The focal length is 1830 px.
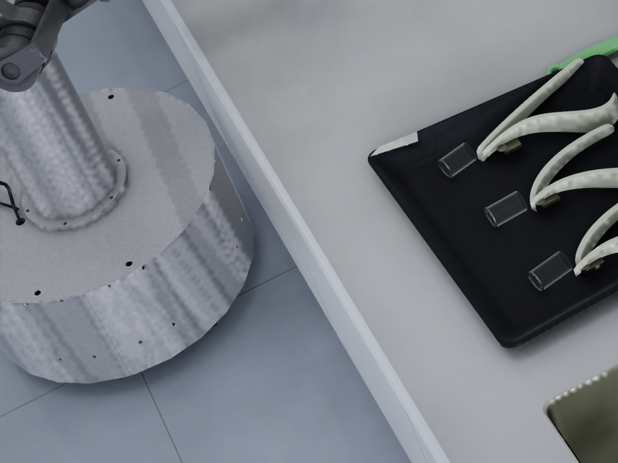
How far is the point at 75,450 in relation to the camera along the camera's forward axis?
3.13 meters

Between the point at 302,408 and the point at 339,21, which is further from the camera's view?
the point at 302,408

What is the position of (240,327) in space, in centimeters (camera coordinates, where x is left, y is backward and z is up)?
(12.0, -321.9, -17.0)

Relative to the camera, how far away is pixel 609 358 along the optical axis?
1.90 metres

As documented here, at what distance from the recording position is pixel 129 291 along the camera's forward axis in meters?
3.01

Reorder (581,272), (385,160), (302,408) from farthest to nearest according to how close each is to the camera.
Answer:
(302,408)
(385,160)
(581,272)

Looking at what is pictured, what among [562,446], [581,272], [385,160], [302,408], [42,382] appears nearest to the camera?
[562,446]

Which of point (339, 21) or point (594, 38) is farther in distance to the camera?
point (339, 21)

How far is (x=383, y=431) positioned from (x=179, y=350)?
40.1cm

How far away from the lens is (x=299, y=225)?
7.100ft

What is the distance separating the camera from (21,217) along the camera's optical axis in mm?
3161

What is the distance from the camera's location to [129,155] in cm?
319.1

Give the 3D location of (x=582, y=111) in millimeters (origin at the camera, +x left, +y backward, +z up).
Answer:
(-315, -2102, 138)

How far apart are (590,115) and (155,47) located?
186.0 centimetres

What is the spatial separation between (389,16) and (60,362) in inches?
41.21

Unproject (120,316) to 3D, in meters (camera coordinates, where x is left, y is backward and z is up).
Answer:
(0.313, -3.042, -0.142)

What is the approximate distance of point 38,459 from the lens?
123.79 inches

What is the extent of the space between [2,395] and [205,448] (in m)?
0.44

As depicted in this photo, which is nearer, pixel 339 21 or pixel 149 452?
pixel 339 21

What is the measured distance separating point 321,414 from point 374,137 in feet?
2.98

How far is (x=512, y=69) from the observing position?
88.35 inches

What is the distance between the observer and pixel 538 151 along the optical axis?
213.2 centimetres

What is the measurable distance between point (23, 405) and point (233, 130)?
25.80 inches
